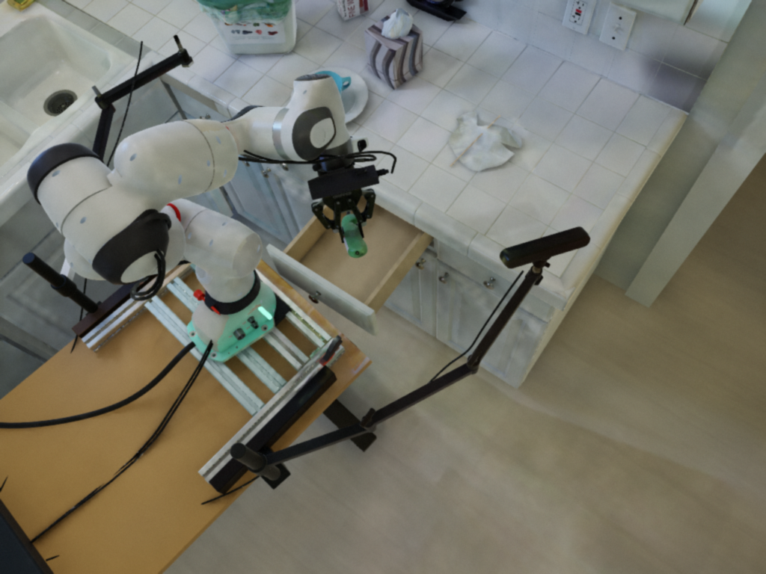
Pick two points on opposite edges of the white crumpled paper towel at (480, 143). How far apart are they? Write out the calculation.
Actual span: about 16.2 cm
Edges: (454, 131), (509, 158)
Span in the image = sqrt((509 - 454)^2 + (158 - 131)^2) = 61 px
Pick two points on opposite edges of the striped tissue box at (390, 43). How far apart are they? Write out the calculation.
Actual span: about 16.9 cm
Edges: (375, 23), (414, 75)
Span in the image = sqrt((414 - 375)^2 + (75 - 23)^2) = 65 px
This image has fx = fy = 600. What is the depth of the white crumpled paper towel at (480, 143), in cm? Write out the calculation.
Distance from the camera = focal length * actual span / span in the image = 600 * 16.2 / 61 = 159.3 cm
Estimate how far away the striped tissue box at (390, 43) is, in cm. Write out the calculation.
Distance from the camera = focal length * actual span / span in the image = 600 * 16.9 / 65 = 156.0 cm
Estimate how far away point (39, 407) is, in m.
1.445
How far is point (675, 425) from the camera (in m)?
2.111
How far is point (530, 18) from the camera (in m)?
1.603
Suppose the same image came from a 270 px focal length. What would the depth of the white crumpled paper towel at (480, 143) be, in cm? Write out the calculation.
Distance from the camera = focal length * actual span / span in the image = 270 * 16.2 / 61 = 71.7 cm
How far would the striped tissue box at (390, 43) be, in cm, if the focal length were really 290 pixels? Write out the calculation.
Distance from the camera = focal length * actual span / span in the image = 290 * 16.9 / 65 = 75.4 cm
